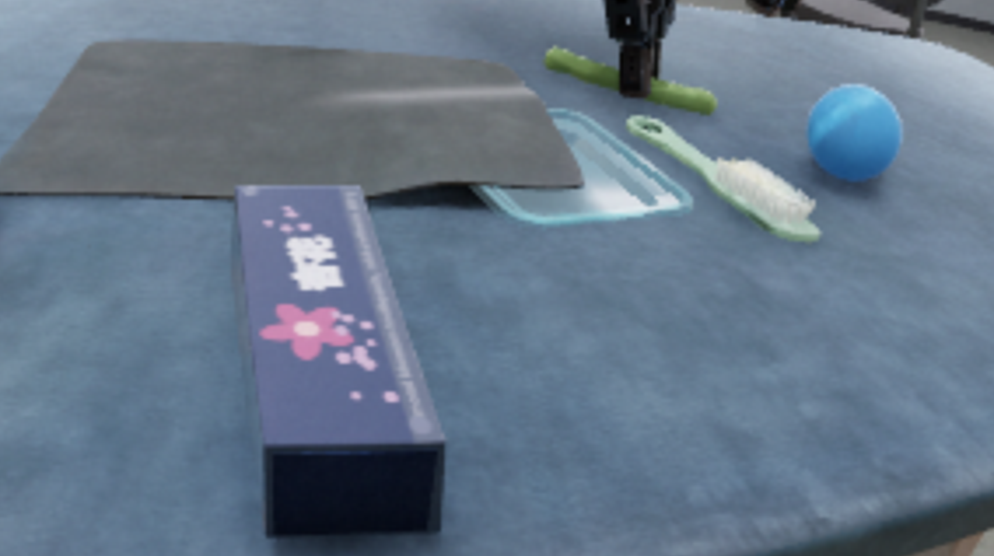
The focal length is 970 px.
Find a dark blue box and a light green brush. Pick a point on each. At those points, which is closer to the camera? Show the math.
Dark blue box: pixel (341, 347), depth ≈ 28.6 cm
Light green brush: pixel (736, 176), depth ≈ 52.6 cm
Depths: 28.6 < 52.6
Closer to the camera: dark blue box
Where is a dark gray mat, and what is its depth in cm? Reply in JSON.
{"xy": [355, 138], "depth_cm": 48.7}
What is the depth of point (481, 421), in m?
0.33
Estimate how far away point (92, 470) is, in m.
0.27
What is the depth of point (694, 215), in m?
0.51
